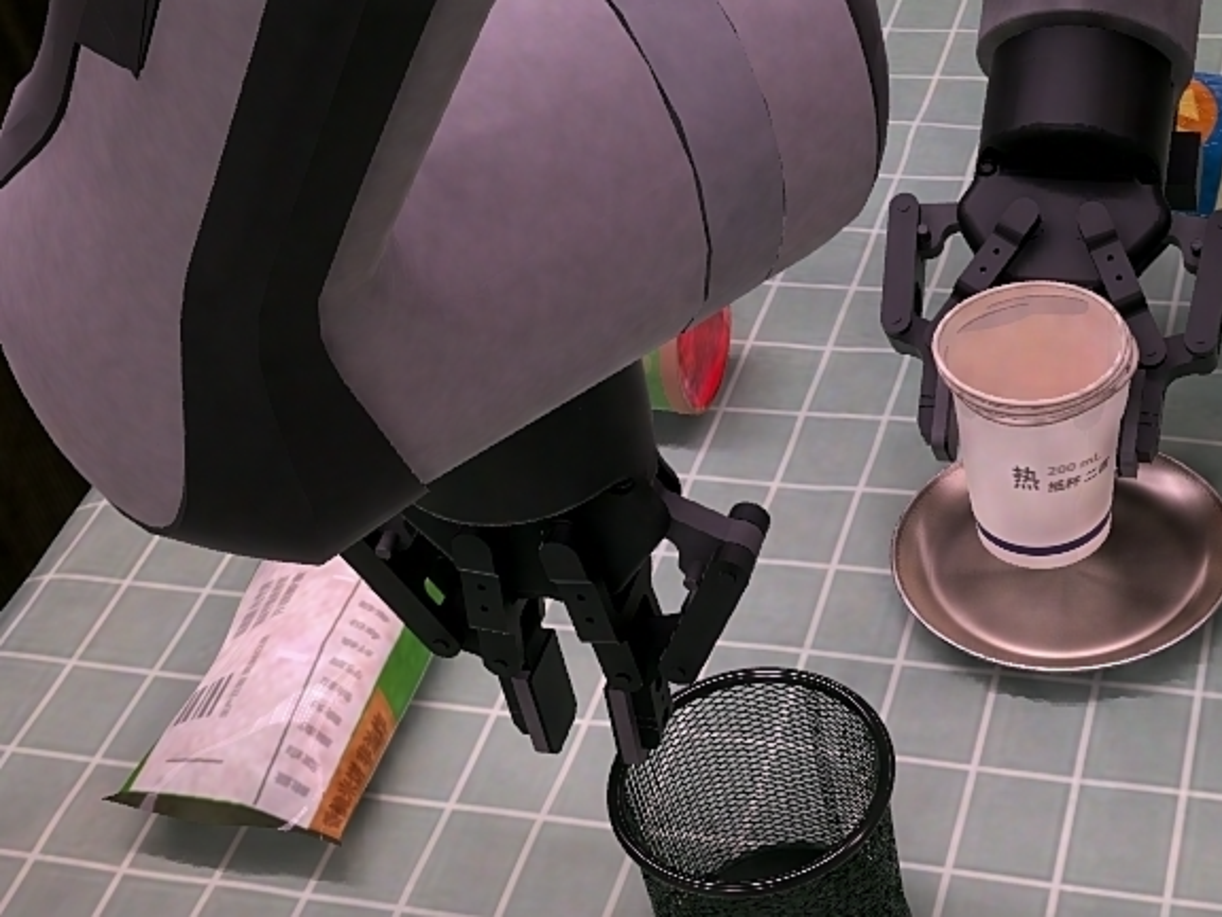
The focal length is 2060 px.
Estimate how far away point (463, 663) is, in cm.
84.0
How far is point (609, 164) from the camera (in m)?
0.369
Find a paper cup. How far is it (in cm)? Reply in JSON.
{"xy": [1053, 364], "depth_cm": 80.9}
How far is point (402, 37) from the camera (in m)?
0.263
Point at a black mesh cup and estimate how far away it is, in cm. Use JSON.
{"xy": [783, 867], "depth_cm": 73.8}
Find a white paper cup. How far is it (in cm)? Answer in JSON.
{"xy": [1025, 510], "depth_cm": 78.3}
